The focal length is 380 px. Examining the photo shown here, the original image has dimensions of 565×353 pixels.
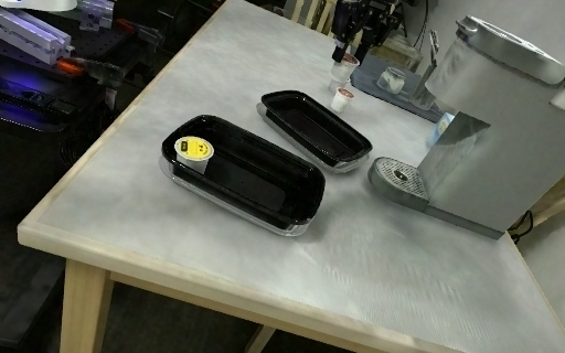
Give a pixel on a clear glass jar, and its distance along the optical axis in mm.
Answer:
[388, 81], 1143 mm

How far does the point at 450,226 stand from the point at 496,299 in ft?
0.497

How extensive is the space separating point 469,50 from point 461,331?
38.6 cm

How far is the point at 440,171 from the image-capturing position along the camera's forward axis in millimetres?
670

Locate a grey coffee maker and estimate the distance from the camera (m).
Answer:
(509,147), 0.602 m

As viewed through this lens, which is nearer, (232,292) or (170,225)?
(232,292)

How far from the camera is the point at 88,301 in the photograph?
0.494 meters

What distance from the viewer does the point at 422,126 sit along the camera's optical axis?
105.4cm

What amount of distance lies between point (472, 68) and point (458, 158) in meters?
0.154

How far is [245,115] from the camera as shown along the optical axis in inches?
28.93

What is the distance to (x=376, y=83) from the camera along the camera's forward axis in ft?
3.890

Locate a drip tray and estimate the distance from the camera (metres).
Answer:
(393, 184), 0.670 metres

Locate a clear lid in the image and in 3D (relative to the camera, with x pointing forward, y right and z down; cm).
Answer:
[163,163], at (51.2, -15.9, -1.7)

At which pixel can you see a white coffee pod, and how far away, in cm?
[339, 72], 73.0 cm

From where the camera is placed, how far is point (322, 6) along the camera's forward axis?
87.00 inches

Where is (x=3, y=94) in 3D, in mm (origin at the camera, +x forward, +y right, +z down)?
(543, -395, -116)

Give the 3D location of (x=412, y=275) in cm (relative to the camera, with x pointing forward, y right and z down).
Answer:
(55.6, 18.8, 14.3)

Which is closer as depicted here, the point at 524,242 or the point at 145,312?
the point at 524,242

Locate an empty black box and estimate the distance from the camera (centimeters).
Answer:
(306,130), 75.7 centimeters

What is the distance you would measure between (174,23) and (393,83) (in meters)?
1.744

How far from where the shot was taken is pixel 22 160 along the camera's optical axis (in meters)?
1.419

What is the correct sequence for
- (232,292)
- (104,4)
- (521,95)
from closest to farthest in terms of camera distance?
(232,292) → (521,95) → (104,4)

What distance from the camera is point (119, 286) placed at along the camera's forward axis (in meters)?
1.186
